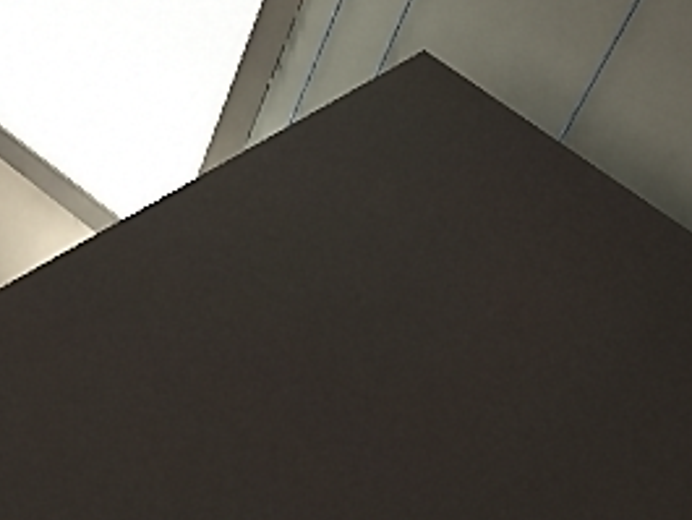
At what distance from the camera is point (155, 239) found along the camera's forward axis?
108.6cm

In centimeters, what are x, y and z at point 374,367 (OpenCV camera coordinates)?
(2.3, 8.3, 106.5)

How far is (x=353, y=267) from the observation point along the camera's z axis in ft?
3.758

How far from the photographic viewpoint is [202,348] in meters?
1.016

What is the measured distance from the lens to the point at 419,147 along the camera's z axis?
131.6 cm

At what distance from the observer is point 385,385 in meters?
1.054

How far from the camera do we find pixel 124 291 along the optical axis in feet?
3.385

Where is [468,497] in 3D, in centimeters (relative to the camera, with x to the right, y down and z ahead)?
(9.1, 17.3, 99.8)

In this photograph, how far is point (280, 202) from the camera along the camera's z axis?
3.859 feet

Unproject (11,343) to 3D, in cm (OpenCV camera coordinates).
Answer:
(-23.0, 5.6, 95.7)

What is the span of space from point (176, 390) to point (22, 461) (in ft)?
0.420

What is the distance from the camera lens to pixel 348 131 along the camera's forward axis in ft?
4.242

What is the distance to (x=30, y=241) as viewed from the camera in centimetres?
216.2
